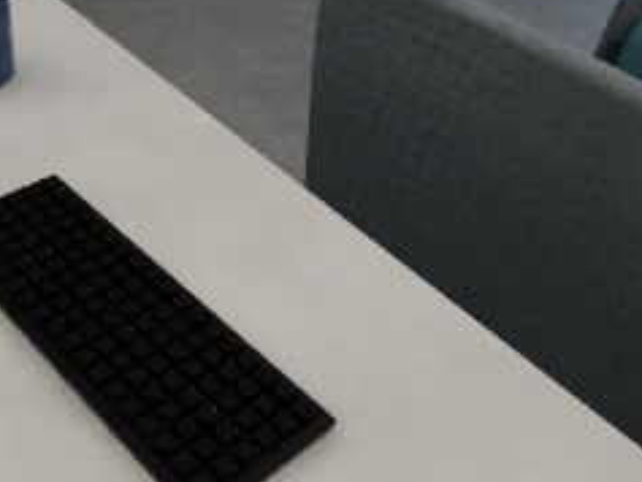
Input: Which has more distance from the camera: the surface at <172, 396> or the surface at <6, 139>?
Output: the surface at <6, 139>
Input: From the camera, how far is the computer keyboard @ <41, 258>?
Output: 618 mm
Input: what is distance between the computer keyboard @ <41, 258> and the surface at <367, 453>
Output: 300 mm
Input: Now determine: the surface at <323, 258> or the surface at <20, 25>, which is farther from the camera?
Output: the surface at <20, 25>
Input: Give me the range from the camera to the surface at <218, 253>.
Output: 691 mm
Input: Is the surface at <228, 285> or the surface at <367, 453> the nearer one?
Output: the surface at <367, 453>
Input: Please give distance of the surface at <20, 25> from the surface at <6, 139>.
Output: 246 mm
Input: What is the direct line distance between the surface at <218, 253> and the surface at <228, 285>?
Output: 41 mm
